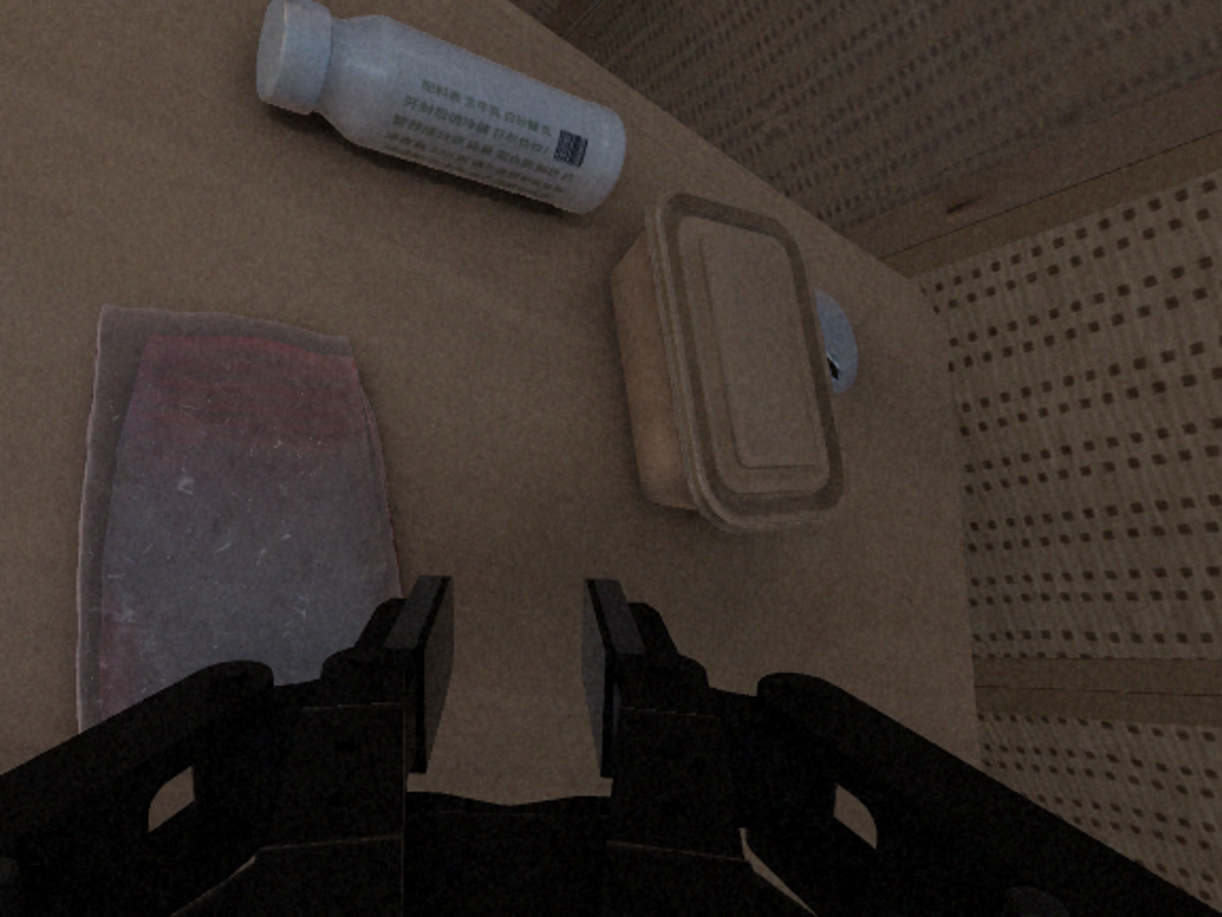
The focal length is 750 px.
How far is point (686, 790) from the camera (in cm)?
7.5
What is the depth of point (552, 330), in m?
0.39
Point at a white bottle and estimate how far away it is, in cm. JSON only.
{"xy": [455, 126], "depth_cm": 32.2}
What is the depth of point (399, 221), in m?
0.35
